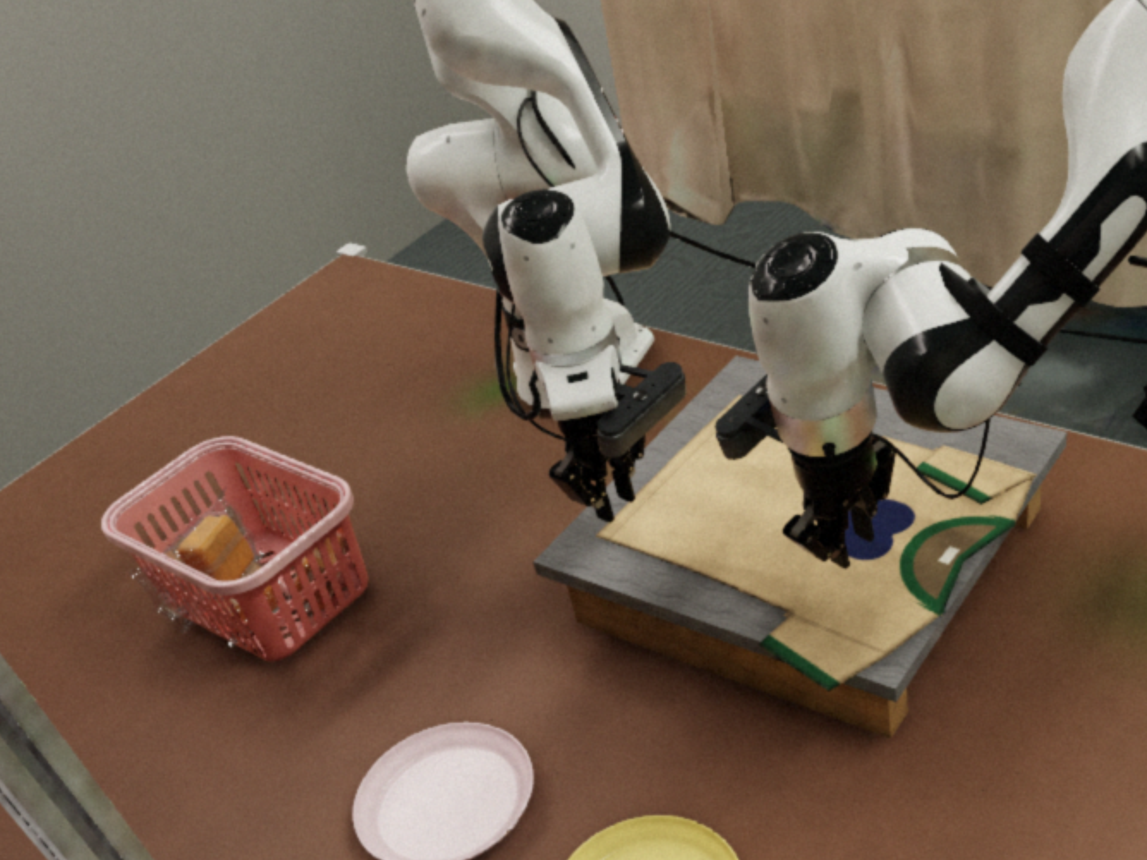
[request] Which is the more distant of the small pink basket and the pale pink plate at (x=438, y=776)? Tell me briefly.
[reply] Farther: the small pink basket
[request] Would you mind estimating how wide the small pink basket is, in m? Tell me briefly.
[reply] I'd estimate 0.29 m.
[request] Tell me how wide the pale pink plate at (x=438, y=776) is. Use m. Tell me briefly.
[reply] I'd estimate 0.19 m.
